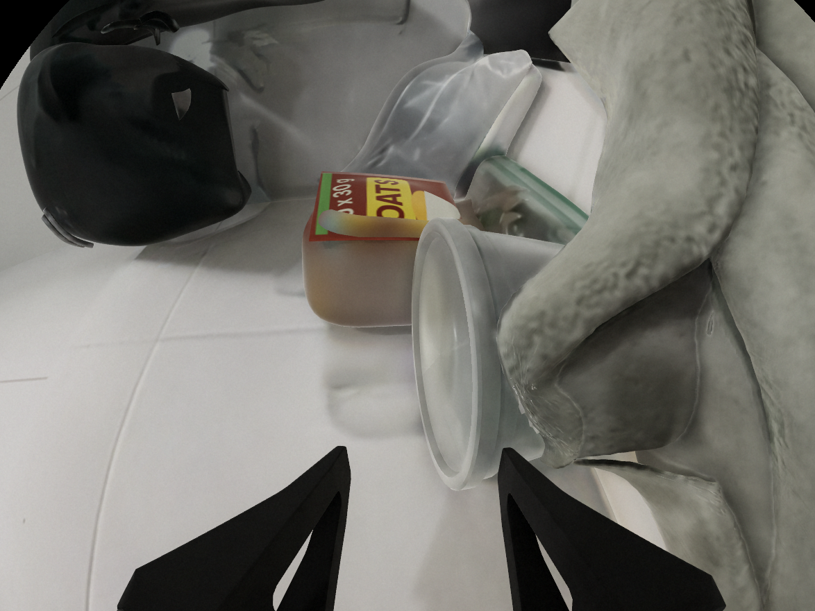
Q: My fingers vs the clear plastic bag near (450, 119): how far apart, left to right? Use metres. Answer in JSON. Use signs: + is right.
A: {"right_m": 0.019}
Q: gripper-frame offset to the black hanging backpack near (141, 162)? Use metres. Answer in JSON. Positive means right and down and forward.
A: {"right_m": -0.239, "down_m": -0.139, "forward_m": 0.158}
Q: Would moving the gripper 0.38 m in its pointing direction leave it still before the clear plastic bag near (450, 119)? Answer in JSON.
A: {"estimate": false}
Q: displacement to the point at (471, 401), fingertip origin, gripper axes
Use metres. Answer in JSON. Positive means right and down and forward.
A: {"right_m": 0.016, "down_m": -0.014, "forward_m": 0.015}
